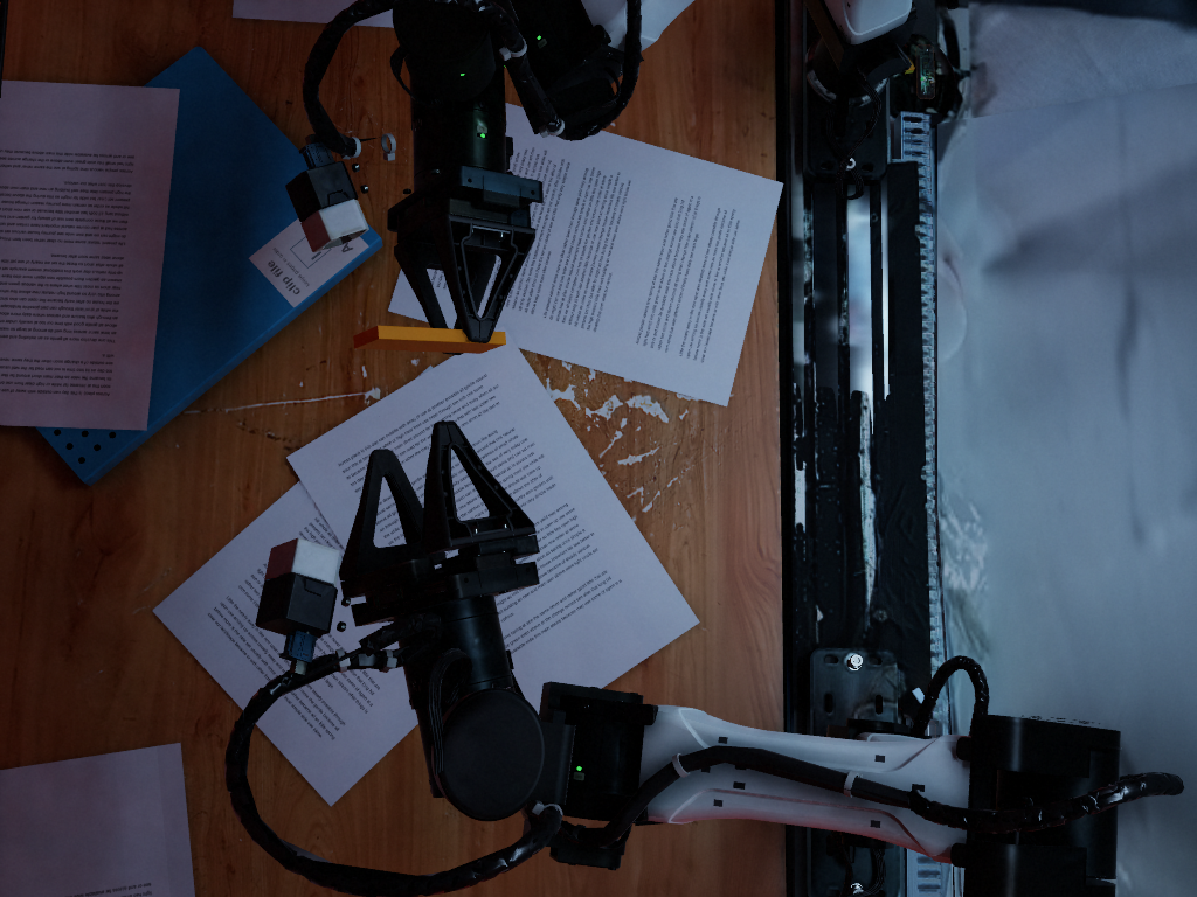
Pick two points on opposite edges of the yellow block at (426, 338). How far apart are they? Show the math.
True span ~ 9.7 cm
Opposite edges: (353, 336), (506, 342)
Apparent span = sqrt((506 - 353)**2 + (342 - 336)**2) = 153 px
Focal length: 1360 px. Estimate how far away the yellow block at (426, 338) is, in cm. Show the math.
Distance = focal length * true span / apparent span = 1360 * 9.7 / 153 = 86.2 cm
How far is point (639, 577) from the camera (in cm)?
111.8
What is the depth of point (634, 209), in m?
1.180
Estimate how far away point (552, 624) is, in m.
1.104
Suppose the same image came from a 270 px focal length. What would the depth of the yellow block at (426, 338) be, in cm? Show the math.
Distance = focal length * true span / apparent span = 270 * 9.7 / 153 = 17.1 cm
